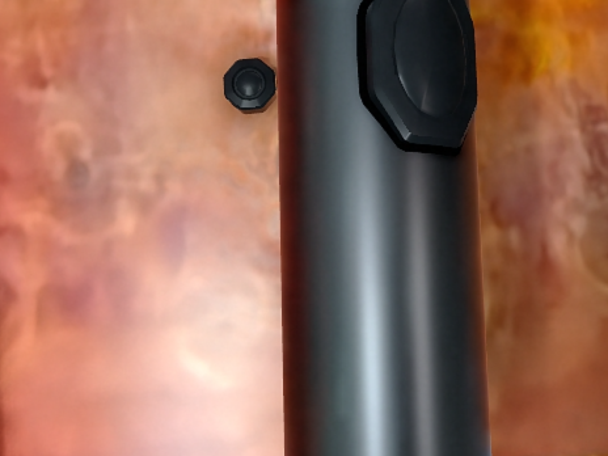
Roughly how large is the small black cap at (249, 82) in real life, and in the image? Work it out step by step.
Real size ≈ 1.5 cm
Edges: (247, 59), (253, 113)
Apparent size = sqrt((253 - 247)^2 + (113 - 59)^2) = 54 px
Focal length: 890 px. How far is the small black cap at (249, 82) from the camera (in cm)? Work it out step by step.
Depth = focal length * real size / apparent size = 890 * 1.5 / 54 = 24.7 cm
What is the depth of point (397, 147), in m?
0.104
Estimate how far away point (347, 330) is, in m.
0.102
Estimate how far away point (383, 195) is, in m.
0.103
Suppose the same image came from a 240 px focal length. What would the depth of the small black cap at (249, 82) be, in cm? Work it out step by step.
Depth = focal length * real size / apparent size = 240 * 1.5 / 54 = 6.7 cm
